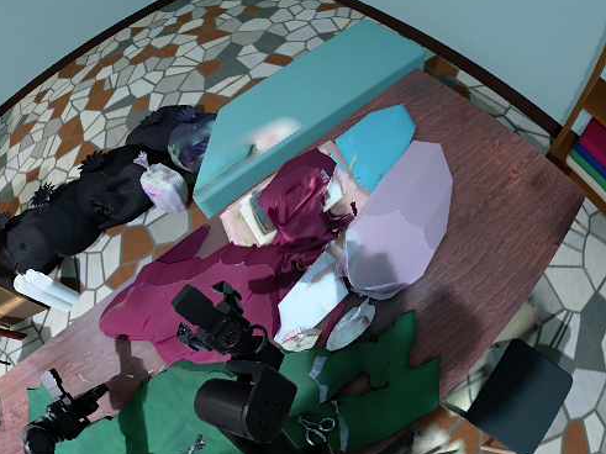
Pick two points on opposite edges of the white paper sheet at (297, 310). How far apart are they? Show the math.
Actual size: about 21.7 cm
Edges: (277, 331), (334, 274)
Apparent size = sqrt((334 - 277)^2 + (331 - 274)^2) = 81 px
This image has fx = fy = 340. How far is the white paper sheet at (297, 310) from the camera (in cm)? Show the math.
Depth = focal length * actual size / apparent size = 340 * 21.7 / 81 = 91.1 cm
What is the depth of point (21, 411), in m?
0.793
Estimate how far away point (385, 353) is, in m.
0.757
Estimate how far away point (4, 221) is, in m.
1.614
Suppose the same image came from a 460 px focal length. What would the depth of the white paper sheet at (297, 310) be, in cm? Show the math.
Depth = focal length * actual size / apparent size = 460 * 21.7 / 81 = 123.2 cm
